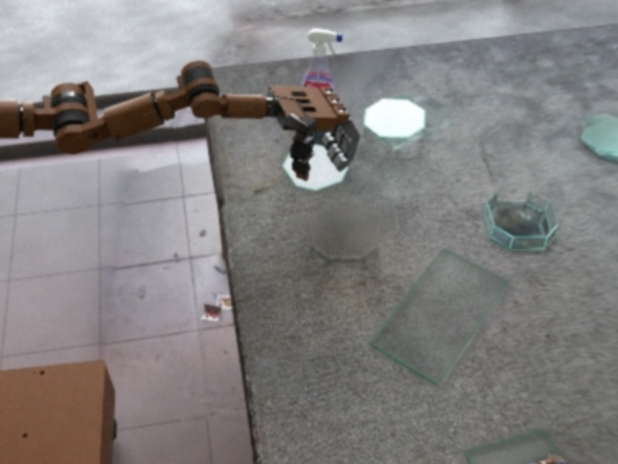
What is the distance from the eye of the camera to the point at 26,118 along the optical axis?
153.5cm

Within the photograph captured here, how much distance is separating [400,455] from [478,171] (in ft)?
2.473

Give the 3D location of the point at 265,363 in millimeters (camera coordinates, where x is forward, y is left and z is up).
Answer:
(1461, 84, -251)

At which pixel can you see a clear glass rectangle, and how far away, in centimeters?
(432,325), 151.7 centimeters

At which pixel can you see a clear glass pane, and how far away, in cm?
[496,457], 133.8 cm

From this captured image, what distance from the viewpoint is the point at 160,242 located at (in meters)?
2.680

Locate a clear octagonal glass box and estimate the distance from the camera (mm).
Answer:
[532, 221], 1706 mm

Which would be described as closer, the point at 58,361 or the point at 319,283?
the point at 319,283

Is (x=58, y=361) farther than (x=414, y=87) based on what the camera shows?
Yes

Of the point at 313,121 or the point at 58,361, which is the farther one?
the point at 58,361

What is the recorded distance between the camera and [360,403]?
1408 mm

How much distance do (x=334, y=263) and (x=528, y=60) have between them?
919 millimetres

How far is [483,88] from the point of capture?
2.027 m

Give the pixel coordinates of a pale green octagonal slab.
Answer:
(613, 142)

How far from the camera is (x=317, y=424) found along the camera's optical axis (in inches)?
54.31

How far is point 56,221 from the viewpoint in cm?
274.3

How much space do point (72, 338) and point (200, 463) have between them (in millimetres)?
609

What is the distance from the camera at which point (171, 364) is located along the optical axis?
7.722ft

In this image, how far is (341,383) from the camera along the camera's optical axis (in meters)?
1.435

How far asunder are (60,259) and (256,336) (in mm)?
1368

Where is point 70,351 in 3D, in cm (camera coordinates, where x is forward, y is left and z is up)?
(238.0, 75.4, -37.7)
